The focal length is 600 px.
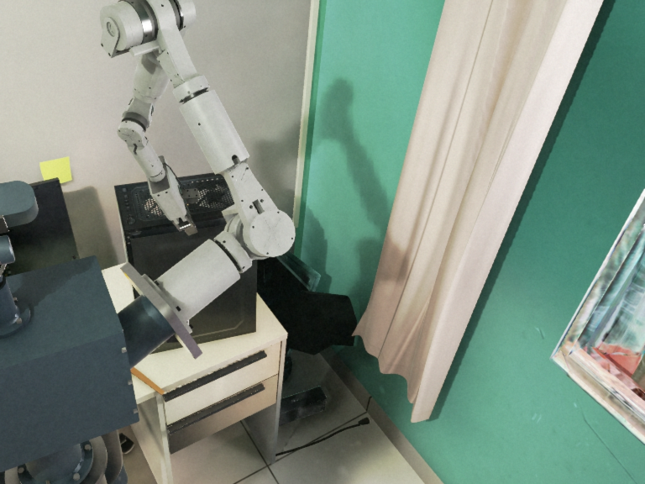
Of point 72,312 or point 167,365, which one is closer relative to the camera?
point 72,312

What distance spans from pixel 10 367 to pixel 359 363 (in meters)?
1.743

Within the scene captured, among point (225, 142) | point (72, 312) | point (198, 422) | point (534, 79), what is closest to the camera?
point (72, 312)

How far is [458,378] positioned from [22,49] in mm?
1495

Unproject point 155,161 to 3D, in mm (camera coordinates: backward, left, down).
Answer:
(-1168, 324, -156)

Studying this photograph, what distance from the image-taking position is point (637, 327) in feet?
4.940

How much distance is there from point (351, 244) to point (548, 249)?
0.843 metres

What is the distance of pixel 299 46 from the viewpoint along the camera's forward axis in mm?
1854

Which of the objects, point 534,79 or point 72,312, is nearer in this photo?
point 72,312

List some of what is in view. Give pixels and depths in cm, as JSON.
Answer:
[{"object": "white desk drawer", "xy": [200, 388], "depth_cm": 166.0}, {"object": "yellow sticky note", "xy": [46, 168], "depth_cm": 162.7}]

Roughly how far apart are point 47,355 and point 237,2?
1.205 meters

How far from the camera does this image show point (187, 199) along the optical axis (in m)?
1.286

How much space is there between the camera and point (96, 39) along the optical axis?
1499 millimetres

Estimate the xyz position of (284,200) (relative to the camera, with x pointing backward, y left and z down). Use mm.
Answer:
(-2239, 142, -155)

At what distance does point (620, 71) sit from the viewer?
3.710ft

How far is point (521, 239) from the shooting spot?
1464mm

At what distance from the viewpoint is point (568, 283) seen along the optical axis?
138.8cm

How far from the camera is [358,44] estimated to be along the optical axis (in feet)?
5.741
